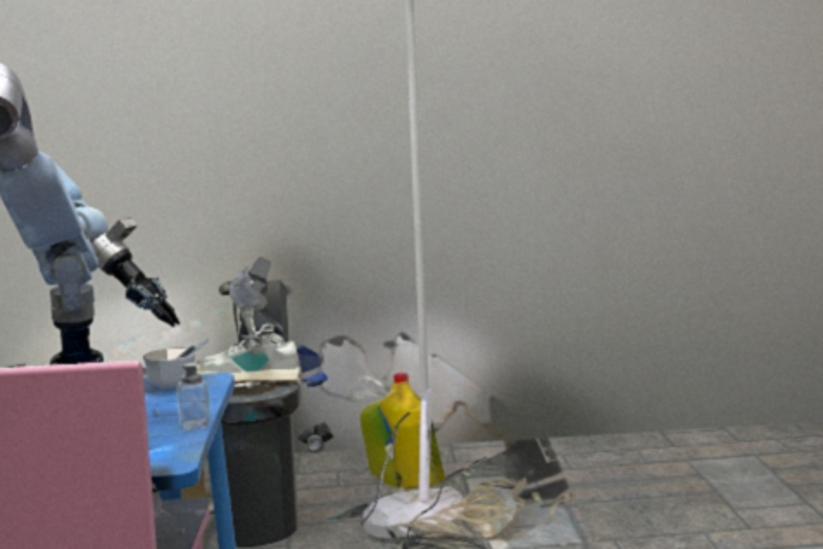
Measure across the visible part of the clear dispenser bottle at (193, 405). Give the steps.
Actual size ≈ 8.1 cm
Opposite edges: (193, 385), (193, 427)
Size in the image = 427 - 385 = 42 px
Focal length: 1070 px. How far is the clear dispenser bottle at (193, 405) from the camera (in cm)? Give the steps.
Depth = focal length × actual size / size in the image = 1070 × 8.1 / 42 = 206.4 cm
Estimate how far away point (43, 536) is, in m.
1.358
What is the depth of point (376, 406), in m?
2.958
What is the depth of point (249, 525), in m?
2.584
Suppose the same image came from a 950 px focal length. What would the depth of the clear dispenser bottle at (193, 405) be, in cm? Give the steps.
Depth = focal length × actual size / size in the image = 950 × 8.1 / 42 = 183.2 cm
